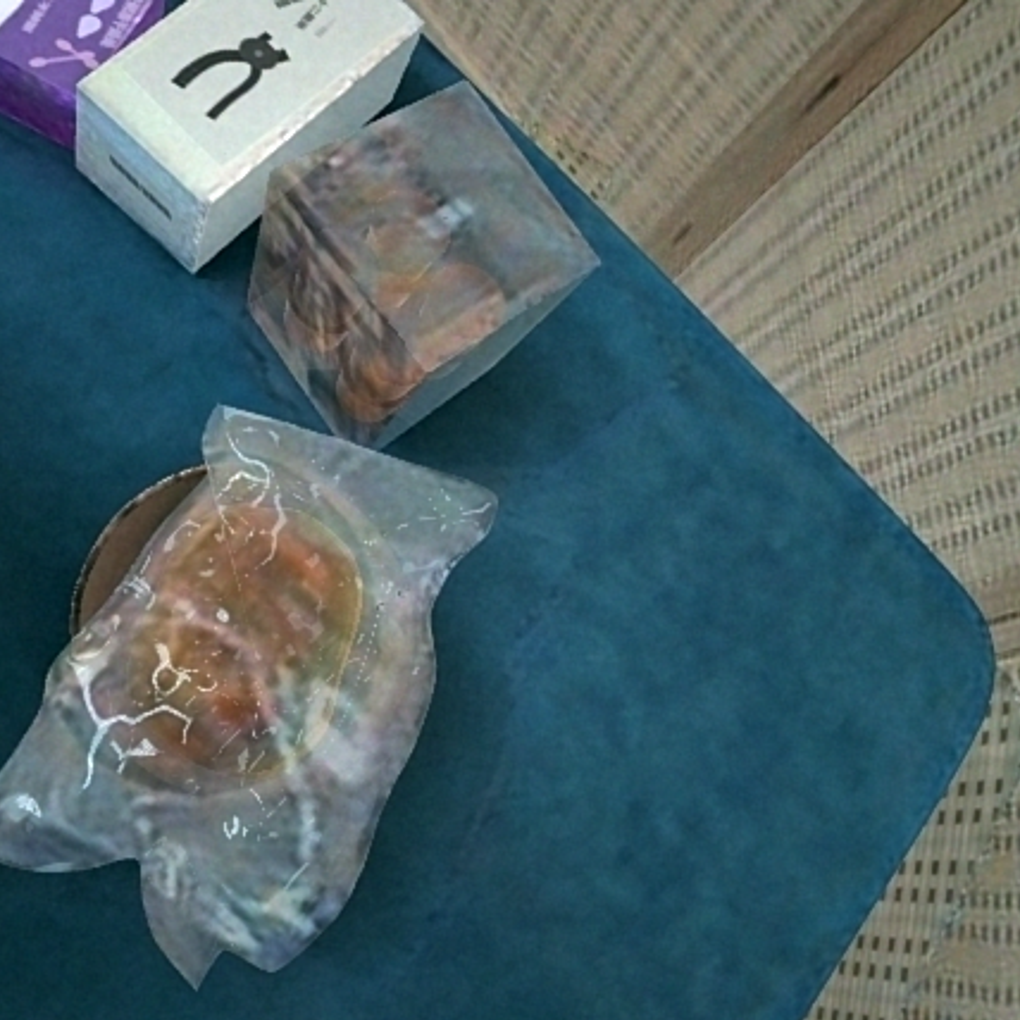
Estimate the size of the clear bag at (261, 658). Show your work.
Physical span ≈ 15.9 cm
Edges: (143, 895), (366, 448)
Span in pixels = √((366 − 143)² + (895 − 448)²) = 500 px
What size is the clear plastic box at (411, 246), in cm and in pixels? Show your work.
Physical span ≈ 12.3 cm
Edges: (274, 347), (528, 162)
Span in pixels = √((528 − 274)² + (347 − 162)²) = 314 px
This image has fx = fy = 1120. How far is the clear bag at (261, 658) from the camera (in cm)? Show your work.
Distance = focal length × physical span / span in pixels = 1120 × 15.9 / 500 = 35.6 cm
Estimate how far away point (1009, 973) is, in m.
0.785
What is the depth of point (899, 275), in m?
0.976
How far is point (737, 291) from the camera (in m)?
1.192
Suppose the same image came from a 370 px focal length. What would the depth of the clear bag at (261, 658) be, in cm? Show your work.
Distance = focal length × physical span / span in pixels = 370 × 15.9 / 500 = 11.8 cm
